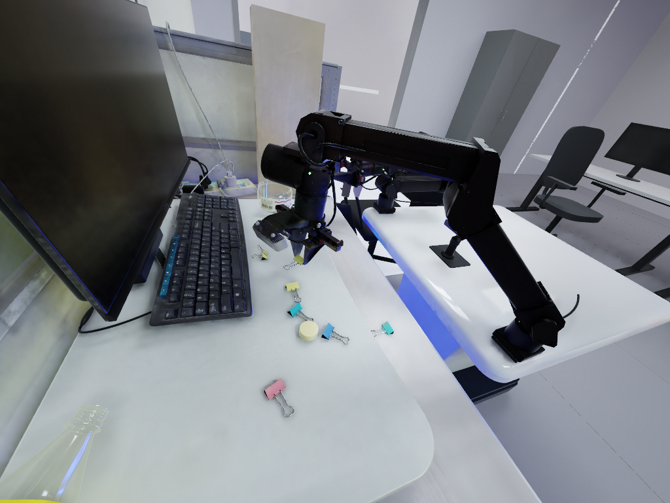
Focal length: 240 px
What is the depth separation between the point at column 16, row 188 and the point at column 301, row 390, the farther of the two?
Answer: About 14.6 centimeters.
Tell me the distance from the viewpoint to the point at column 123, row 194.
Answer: About 34.3 centimeters from the camera.
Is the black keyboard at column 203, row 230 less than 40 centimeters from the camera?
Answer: No.
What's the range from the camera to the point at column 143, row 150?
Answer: Roughly 41.7 centimeters.
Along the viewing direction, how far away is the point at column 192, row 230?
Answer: 53.6 centimeters from the camera.
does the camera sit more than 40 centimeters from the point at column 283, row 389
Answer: No.
